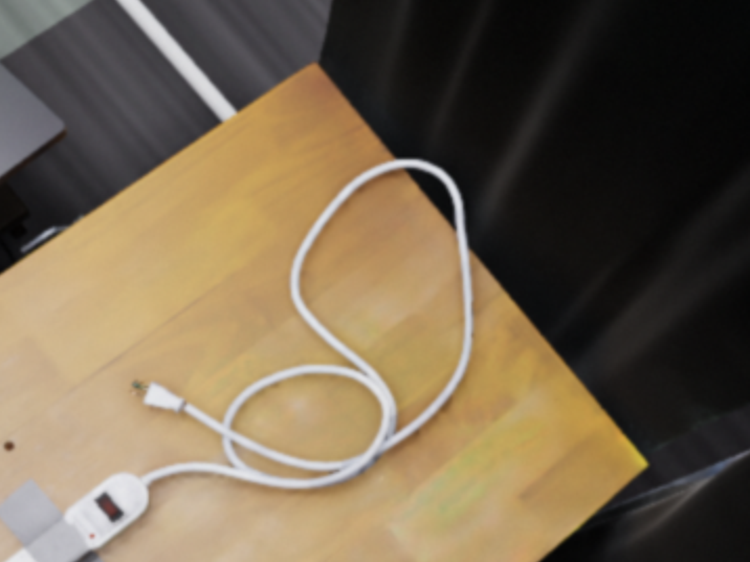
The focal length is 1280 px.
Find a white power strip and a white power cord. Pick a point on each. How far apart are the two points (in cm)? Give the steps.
White power strip: at (128, 495), depth ≈ 129.1 cm
White power cord: at (348, 466), depth ≈ 135.0 cm
Difference across the image ≈ 21.6 cm
Depth difference = 135.0 − 129.1 = 5.9 cm
Distance = √(difference across the image² + depth difference²) = √(21.6² + 5.9²) = 22.4 cm
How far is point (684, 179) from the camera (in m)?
1.090
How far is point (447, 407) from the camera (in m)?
1.410
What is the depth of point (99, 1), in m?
2.183
